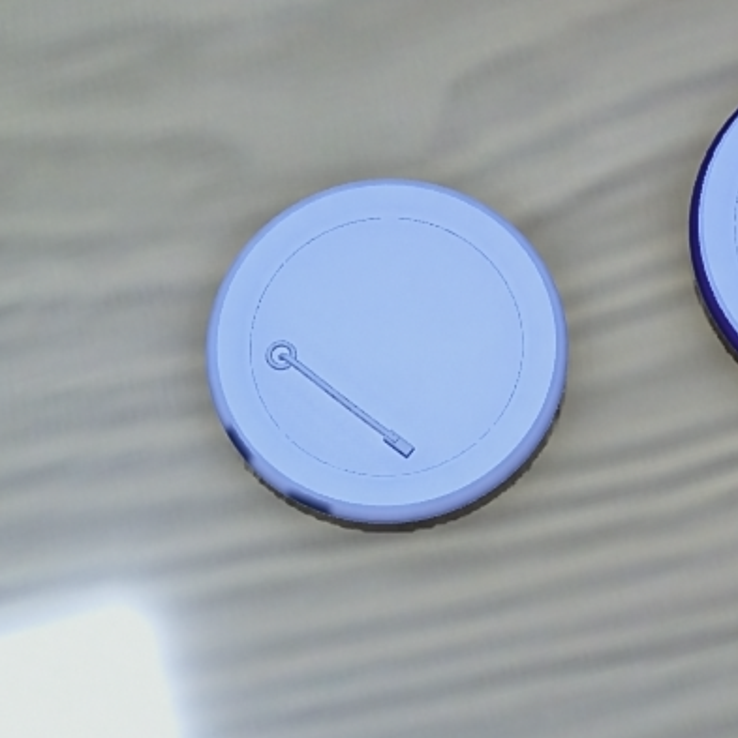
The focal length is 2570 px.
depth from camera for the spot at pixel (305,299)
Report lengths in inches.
12.5
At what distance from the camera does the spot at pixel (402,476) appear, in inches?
12.2
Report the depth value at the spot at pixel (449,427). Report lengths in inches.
12.3
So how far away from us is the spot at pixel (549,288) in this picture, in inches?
12.5
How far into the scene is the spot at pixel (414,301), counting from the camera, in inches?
12.5
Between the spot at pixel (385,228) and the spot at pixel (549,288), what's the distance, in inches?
0.9
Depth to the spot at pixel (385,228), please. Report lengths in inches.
12.6
